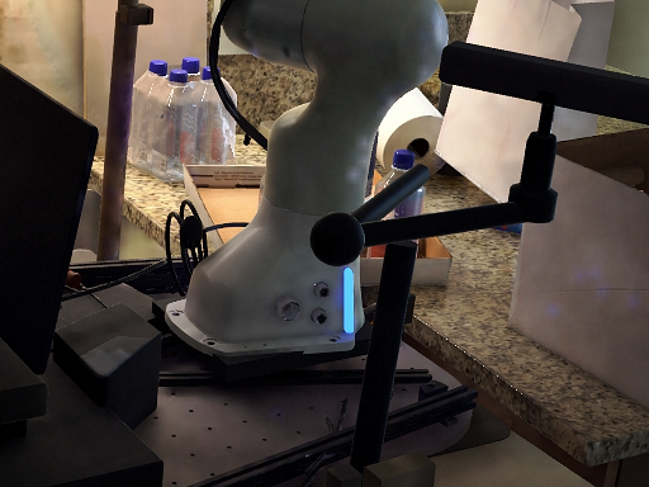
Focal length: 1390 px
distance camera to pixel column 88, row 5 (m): 2.3
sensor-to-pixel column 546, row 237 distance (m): 1.8
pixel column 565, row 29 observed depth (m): 2.1
